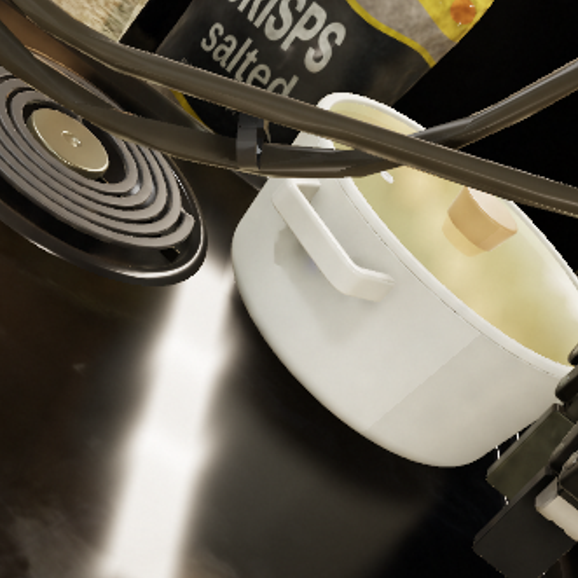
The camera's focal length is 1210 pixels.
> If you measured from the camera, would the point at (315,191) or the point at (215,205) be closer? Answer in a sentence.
The point at (315,191) is nearer.
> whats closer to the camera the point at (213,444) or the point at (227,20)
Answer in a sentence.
Pretty sure it's the point at (213,444).
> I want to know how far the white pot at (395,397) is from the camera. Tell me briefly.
Approximately 70.4 centimeters.
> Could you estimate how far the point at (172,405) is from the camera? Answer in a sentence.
It's 64.9 centimeters away.
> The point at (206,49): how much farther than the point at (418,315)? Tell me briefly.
28.6 centimeters farther.
